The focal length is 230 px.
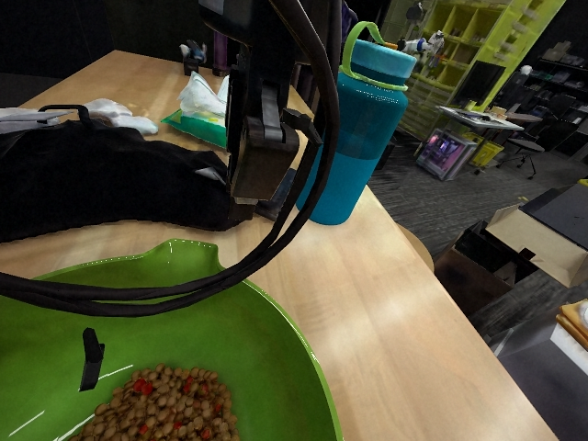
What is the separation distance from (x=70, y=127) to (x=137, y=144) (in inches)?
3.57

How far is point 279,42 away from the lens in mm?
109

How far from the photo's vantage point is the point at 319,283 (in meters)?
0.260

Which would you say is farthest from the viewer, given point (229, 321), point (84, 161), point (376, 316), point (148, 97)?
point (148, 97)

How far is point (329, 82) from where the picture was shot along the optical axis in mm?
61

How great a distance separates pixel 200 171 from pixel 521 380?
1451 mm

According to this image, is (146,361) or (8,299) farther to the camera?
(146,361)

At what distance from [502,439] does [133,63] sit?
1.035 metres

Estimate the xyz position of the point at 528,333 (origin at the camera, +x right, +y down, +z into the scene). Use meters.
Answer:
(1.066, 0.511, 1.032)

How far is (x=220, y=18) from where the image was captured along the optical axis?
0.107m

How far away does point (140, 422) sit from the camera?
13.9cm

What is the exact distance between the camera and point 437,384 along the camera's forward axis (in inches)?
8.22

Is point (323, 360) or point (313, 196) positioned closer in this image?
point (313, 196)

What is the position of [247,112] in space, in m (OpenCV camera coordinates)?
(-0.026, -0.062, 0.130)

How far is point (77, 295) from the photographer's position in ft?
0.257

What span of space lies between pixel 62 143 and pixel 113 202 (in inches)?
5.02

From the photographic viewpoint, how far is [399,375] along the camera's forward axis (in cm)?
20.7
